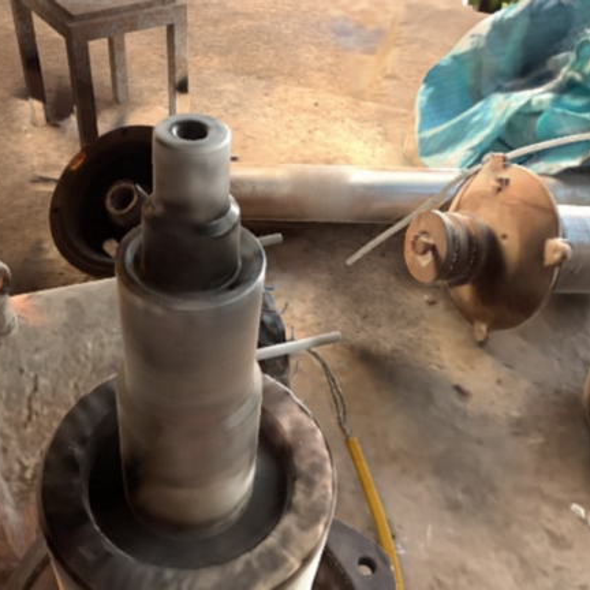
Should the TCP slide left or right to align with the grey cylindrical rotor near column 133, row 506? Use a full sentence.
With respect to the fingers, the grey cylindrical rotor near column 133, row 506 is located on the left.
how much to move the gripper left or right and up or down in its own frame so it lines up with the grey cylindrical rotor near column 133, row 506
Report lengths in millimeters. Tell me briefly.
Move 40 millimetres to the left and 50 millimetres down.
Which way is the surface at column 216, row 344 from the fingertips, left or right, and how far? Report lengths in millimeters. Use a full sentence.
The left/right gap between the gripper fingers and the surface at column 216, row 344 measures 10 millimetres to the left.
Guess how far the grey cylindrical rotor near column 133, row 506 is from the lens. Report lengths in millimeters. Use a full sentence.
Measured from the camera, the grey cylindrical rotor near column 133, row 506 is 217 millimetres away.
